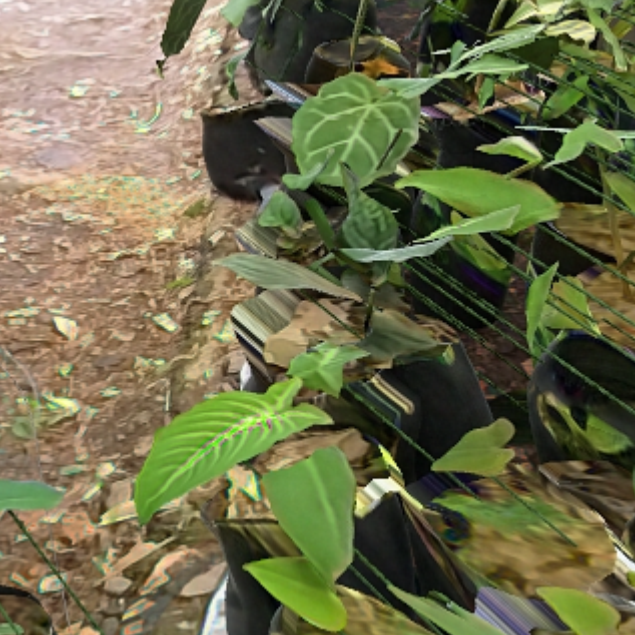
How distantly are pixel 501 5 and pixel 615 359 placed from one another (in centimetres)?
34.9

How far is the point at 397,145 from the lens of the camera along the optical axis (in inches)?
36.19

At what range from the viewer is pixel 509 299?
3.888 ft

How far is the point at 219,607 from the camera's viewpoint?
805 millimetres

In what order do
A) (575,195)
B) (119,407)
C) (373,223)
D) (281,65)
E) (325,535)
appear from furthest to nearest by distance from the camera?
1. (281,65)
2. (575,195)
3. (119,407)
4. (373,223)
5. (325,535)

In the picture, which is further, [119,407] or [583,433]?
[119,407]

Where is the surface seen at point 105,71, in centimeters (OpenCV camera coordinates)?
(-36.1, -42.0, 187.3)

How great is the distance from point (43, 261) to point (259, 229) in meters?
0.450

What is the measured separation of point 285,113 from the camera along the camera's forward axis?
134.0 centimetres

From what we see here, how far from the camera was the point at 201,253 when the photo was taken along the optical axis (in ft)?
4.169

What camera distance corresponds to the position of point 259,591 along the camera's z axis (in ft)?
2.269

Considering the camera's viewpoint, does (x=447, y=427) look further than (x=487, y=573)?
Yes

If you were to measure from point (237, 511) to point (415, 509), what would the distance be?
0.376ft

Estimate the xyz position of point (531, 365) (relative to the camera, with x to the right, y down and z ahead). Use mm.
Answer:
(211, 47, 1085)

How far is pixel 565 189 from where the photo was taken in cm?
128.4

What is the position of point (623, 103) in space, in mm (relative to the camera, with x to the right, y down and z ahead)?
(266, -186, 949)

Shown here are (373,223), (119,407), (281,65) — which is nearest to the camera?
(373,223)

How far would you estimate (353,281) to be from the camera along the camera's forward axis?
2.792 feet

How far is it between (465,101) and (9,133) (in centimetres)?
80.7

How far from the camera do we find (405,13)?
1.885 m

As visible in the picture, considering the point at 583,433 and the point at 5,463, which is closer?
the point at 583,433

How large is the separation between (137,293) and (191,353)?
16.5 cm

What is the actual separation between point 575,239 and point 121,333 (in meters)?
0.481
